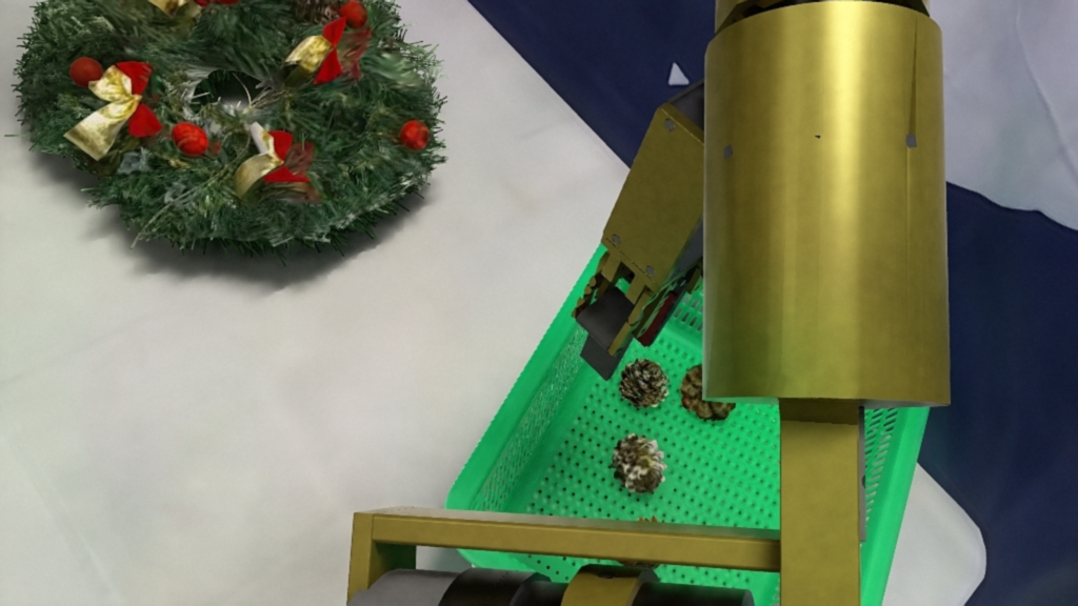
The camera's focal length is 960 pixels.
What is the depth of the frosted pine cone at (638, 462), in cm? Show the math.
True size ≈ 4.3 cm
Edges: (634, 491), (643, 434)
Apparent size = √((643 − 634)² + (491 − 434)²) = 58 px
Distance = focal length × true size ÷ apparent size = 960 × 4.3 ÷ 58 = 71.2 cm
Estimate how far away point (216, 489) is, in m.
0.635
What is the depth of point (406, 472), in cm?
67.7
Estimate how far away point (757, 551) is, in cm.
25.4
